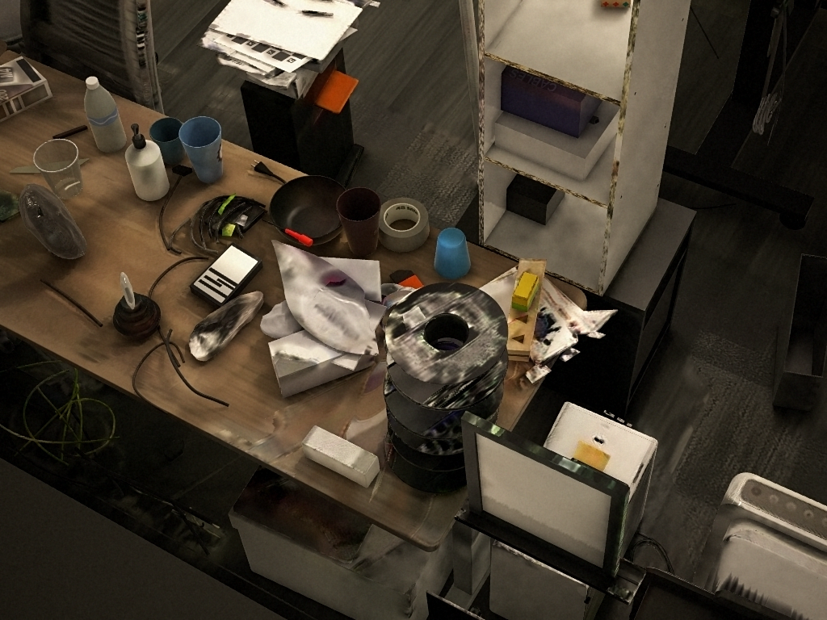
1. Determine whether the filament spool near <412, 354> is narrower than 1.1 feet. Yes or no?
Yes
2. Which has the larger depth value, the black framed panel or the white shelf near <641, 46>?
The white shelf
